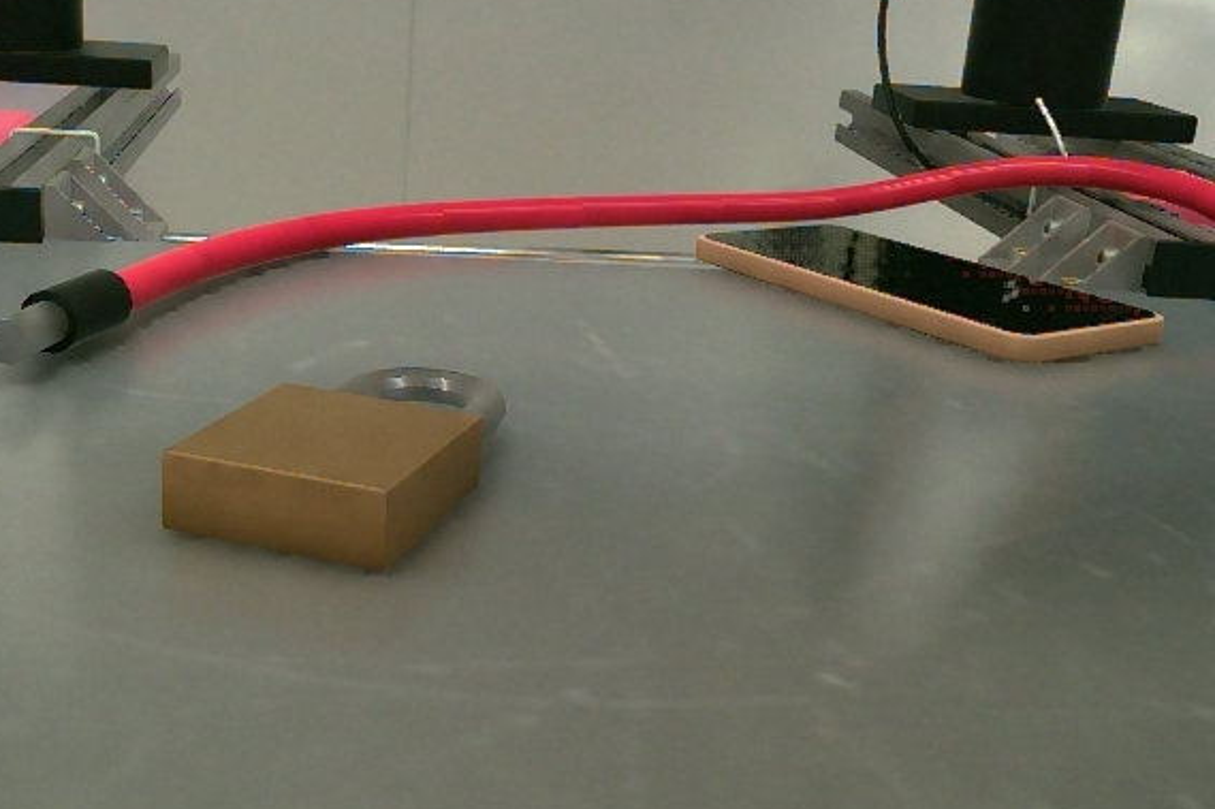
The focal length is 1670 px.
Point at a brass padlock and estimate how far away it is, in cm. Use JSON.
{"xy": [361, 498], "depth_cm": 30.0}
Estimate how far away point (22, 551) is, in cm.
30.3
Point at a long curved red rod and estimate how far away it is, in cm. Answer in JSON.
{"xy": [56, 312], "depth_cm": 40.7}
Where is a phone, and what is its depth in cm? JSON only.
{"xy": [1045, 319], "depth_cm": 49.6}
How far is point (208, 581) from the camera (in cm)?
29.7
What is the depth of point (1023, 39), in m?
0.802
